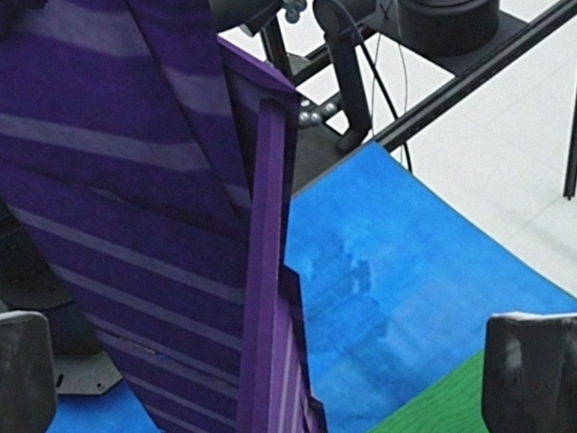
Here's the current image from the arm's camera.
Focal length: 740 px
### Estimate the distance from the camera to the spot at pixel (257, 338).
0.095 m.

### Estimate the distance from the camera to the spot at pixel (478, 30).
0.830 m.

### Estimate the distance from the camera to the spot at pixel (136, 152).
0.140 m.

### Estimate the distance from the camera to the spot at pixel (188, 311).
0.188 m.

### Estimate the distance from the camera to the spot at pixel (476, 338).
0.641 m.

